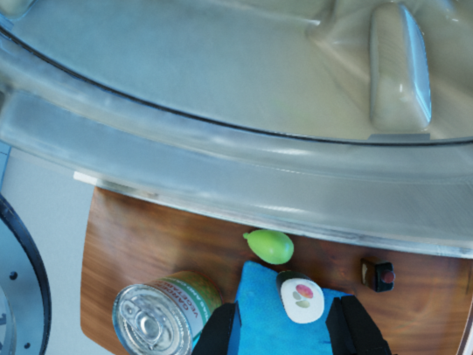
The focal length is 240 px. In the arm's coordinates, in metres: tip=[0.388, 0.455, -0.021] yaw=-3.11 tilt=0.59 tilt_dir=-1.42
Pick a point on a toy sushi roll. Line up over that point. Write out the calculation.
Toy sushi roll: pixel (305, 292)
Where the gripper would land: (286, 291)
Gap right in the image ≈ 0.014 m
Gap up in the image ≈ -0.001 m
Image right, in the arm's axes = (cos(yaw), sin(yaw)) = (cos(-3.11), sin(-3.11)) = (-1.000, -0.032)
Image up, in the arm's axes = (-sin(yaw), cos(yaw)) = (0.032, -1.000)
Move = gap right * image right + gap up * image up = 0.014 * (-1.000, -0.032) + (-0.001) * (0.032, -1.000) = (-0.014, 0.001) m
Goal = tip + move = (0.388, 0.455) + (-0.014, 0.001) = (0.374, 0.456) m
Length of the move = sqrt((-0.014)^2 + 0.001^2) = 0.014 m
Lined up before moving (within 0.02 m)? 0.014 < 0.02, so yes
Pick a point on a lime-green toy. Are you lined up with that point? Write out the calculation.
Lime-green toy: pixel (266, 248)
Where the gripper would land: (286, 291)
Gap right in the image ≈ -0.016 m
Gap up in the image ≈ 0.032 m
Image right, in the arm's axes = (cos(yaw), sin(yaw)) = (cos(-3.11), sin(-3.11)) = (-1.000, -0.032)
Image up, in the arm's axes = (-sin(yaw), cos(yaw)) = (0.032, -1.000)
Move = gap right * image right + gap up * image up = -0.016 * (-1.000, -0.032) + 0.032 * (0.032, -1.000) = (0.017, -0.031) m
Goal = tip + move = (0.388, 0.455) + (0.017, -0.031) = (0.405, 0.424) m
Length of the move = sqrt(0.017^2 + (-0.031)^2) = 0.035 m
Lined up (within 0.02 m)? 0.035 >= 0.02, so no
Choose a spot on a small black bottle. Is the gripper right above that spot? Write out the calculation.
Small black bottle: pixel (369, 274)
Where the gripper would land: (286, 291)
Gap right in the image ≈ 0.067 m
Gap up in the image ≈ 0.008 m
Image right, in the arm's axes = (cos(yaw), sin(yaw)) = (cos(-3.11), sin(-3.11)) = (-1.000, -0.032)
Image up, in the arm's axes = (-sin(yaw), cos(yaw)) = (0.032, -1.000)
Move = gap right * image right + gap up * image up = 0.067 * (-1.000, -0.032) + 0.008 * (0.032, -1.000) = (-0.067, -0.010) m
Goal = tip + move = (0.388, 0.455) + (-0.067, -0.010) = (0.321, 0.445) m
Length of the move = sqrt((-0.067)^2 + (-0.010)^2) = 0.068 m
Lined up (within 0.02 m)? 0.068 >= 0.02, so no
